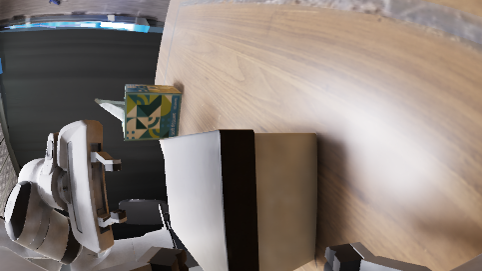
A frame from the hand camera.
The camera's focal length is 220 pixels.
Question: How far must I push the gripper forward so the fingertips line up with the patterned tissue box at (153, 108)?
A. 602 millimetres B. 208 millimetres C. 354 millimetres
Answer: C

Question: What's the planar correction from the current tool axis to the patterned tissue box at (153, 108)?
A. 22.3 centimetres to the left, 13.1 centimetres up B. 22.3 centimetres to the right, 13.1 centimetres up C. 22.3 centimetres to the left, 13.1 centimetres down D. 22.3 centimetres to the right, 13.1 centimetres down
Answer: A

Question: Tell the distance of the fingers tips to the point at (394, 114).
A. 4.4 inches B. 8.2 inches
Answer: A

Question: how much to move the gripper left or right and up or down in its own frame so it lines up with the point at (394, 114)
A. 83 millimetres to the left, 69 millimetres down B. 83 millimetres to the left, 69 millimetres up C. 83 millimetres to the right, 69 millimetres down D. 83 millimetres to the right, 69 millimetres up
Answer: D

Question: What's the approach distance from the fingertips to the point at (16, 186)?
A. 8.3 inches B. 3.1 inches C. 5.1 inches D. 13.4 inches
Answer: C

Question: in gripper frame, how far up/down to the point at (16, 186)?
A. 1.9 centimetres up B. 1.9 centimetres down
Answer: B

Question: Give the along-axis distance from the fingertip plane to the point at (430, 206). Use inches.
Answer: 0.4 inches

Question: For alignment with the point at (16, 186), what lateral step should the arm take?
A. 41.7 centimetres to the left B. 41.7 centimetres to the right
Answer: A

